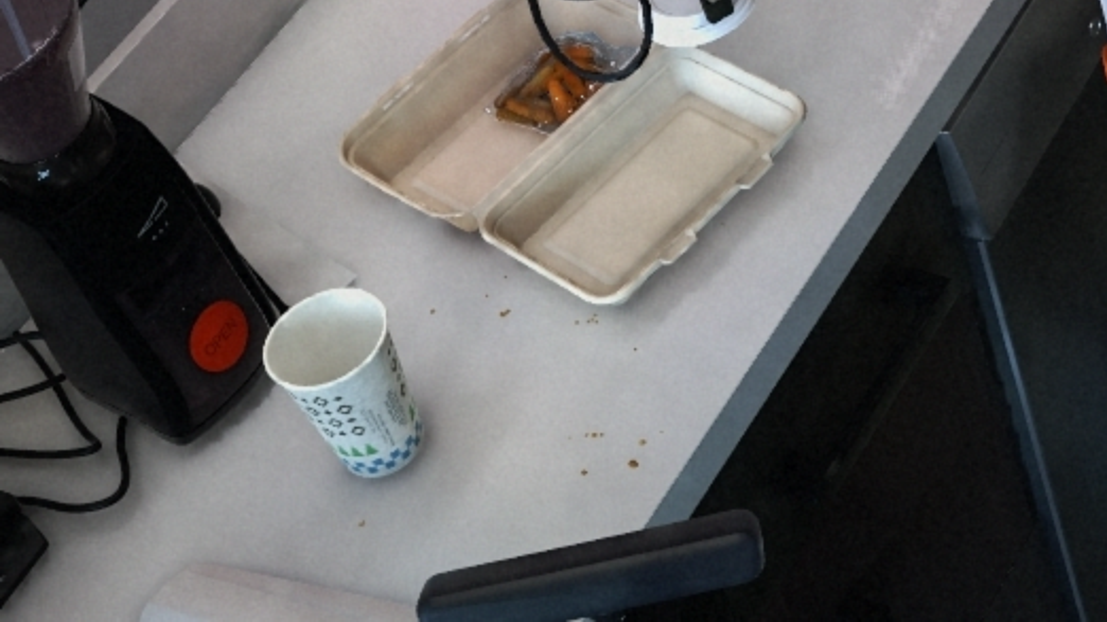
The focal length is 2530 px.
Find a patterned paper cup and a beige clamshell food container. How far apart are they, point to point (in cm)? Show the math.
Patterned paper cup: pixel (314, 361), depth ≈ 174.6 cm
Beige clamshell food container: pixel (624, 185), depth ≈ 187.3 cm
Gap in the image plane ≈ 24.5 cm
Depth gap = 187.3 - 174.6 = 12.7 cm
Straight-line distance = √(gap in the image plane² + depth gap²) = √(24.5² + 12.7²) = 27.6 cm
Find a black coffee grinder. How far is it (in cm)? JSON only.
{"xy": [96, 232], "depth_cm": 170.9}
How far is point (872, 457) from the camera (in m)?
1.940
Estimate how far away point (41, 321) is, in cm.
182.3
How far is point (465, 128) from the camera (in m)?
1.978
